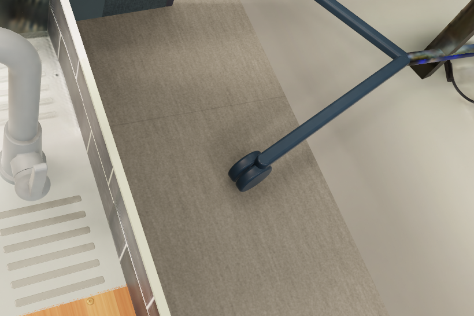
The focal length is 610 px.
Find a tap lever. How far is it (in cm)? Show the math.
Position in the image: (24, 186)
Edge pixels: (14, 186), (49, 179)
Apparent size = √((49 - 14)² + (186 - 179)²) = 36 px
Real size ≈ 3.3 cm
Distance from the camera = focal length · real size / apparent size = 610 · 3.3 / 36 = 55.9 cm
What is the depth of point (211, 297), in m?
1.202
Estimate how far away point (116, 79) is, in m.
1.401
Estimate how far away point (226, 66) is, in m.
1.516
